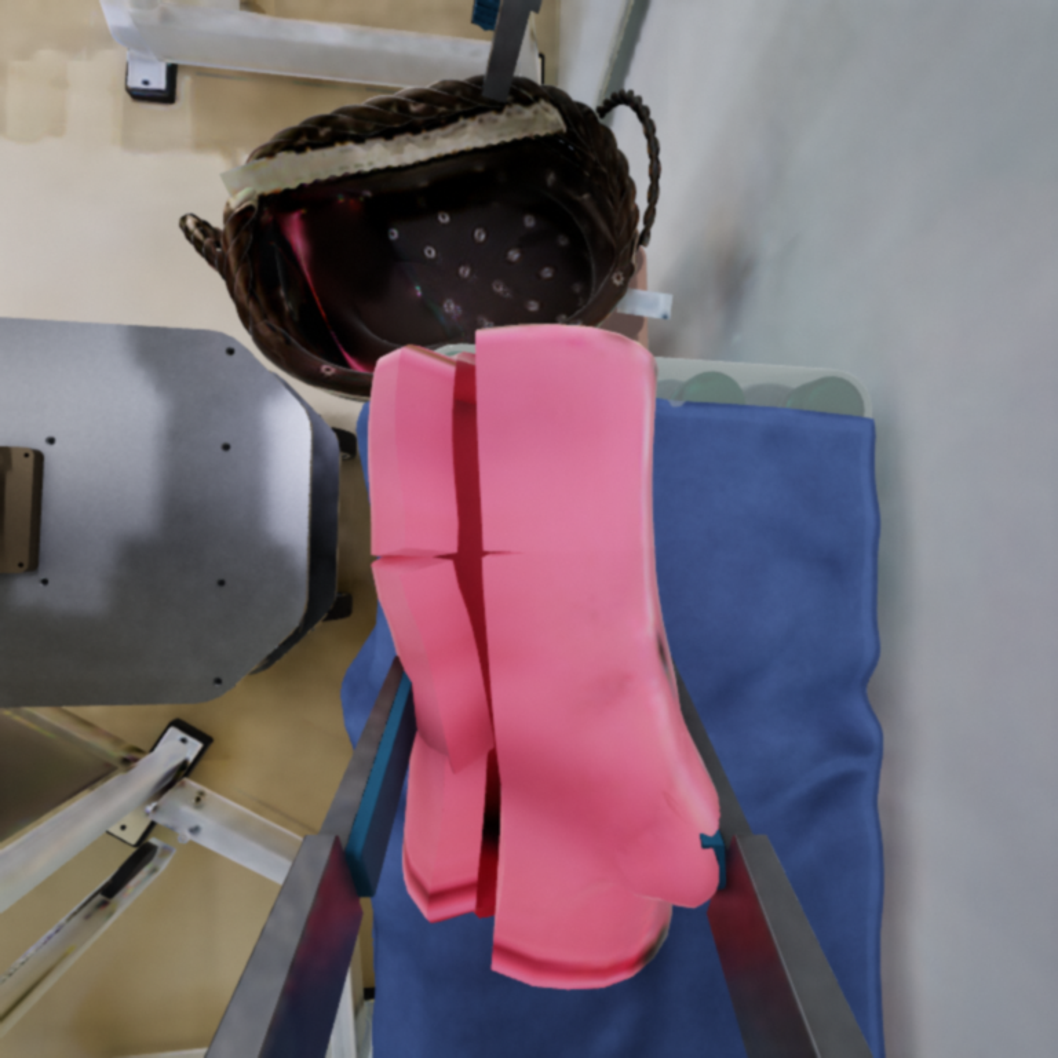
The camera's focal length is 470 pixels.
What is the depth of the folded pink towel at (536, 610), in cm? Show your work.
Real span ≈ 14.0 cm
Edge pixels: (507, 326), (576, 988)
Apparent span = √((576 − 507)² + (988 − 326)²) = 666 px
Depth = focal length × real span / apparent span = 470 × 14.0 / 666 = 9.9 cm
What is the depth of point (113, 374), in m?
0.66
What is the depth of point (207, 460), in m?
0.67
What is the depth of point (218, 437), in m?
0.67
